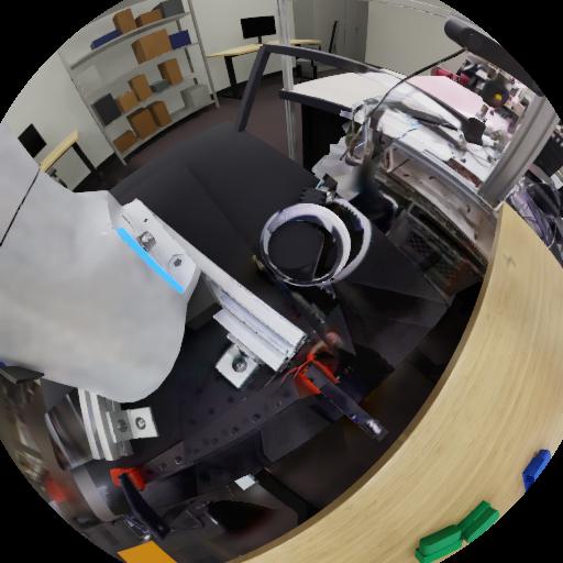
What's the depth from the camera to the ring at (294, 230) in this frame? ~0.236 meters
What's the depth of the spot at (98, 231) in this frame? ~0.090 meters
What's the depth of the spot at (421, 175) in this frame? ~0.691 meters
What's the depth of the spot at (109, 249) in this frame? ~0.093 meters
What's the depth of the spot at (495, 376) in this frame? ~0.189 meters
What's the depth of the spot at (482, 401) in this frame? ~0.179 meters
